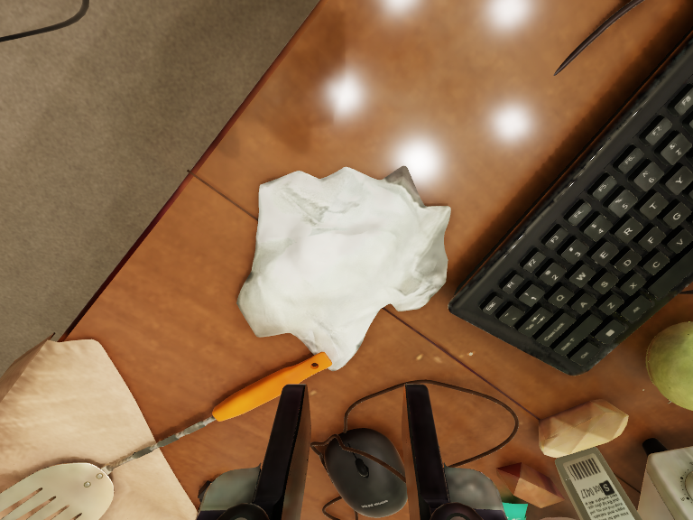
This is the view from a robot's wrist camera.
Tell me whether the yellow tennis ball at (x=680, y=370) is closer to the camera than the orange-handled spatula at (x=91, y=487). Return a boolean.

true

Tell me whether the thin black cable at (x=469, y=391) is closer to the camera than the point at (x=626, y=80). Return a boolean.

false

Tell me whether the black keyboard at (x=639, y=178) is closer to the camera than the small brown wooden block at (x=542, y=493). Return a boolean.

true

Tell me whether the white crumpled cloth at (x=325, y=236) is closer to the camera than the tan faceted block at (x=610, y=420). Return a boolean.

true

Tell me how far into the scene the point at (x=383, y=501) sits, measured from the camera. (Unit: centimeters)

Maybe 35.5 cm.

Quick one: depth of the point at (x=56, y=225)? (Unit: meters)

It's about 1.098 m away.

